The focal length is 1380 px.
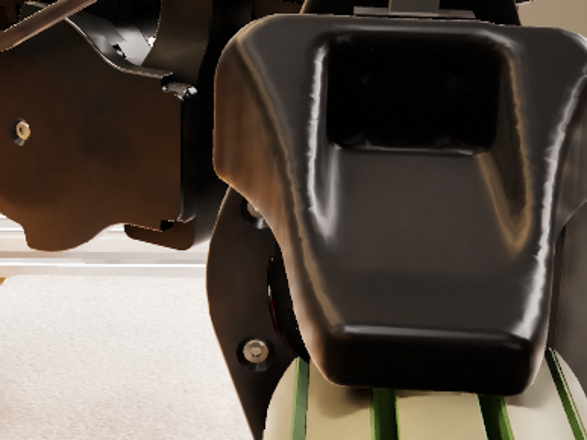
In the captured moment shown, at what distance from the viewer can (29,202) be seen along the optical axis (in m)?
0.320

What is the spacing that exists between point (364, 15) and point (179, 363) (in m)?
0.341

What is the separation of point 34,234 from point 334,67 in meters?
0.152

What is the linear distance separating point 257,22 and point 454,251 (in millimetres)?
55

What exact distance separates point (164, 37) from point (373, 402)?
178 mm

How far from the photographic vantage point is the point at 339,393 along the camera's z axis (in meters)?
0.144

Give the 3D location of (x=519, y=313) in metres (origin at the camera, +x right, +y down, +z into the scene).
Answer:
(0.023, 0.009, 0.140)

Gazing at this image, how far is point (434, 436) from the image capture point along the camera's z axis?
127 mm

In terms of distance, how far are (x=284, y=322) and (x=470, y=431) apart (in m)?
0.102

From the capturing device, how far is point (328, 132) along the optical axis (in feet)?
0.632

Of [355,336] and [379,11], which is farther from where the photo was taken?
[379,11]

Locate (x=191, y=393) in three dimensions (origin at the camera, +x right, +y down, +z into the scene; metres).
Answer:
(-0.037, 0.063, 0.495)

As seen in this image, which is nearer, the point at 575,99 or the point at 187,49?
the point at 575,99

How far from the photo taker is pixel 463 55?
191 mm

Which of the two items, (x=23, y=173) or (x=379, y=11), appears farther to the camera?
(x=23, y=173)

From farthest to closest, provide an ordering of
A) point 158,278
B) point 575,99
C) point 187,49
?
point 158,278 → point 187,49 → point 575,99

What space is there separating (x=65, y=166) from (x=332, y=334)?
0.185 metres

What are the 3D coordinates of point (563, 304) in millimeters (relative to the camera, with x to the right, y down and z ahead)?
(43, 13, 221)

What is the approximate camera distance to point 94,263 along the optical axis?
2.041 ft

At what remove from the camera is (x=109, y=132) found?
0.304 m

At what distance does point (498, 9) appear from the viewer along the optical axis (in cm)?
20.8

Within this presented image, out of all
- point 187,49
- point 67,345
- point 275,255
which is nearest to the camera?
point 275,255

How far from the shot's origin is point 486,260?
15.2 cm
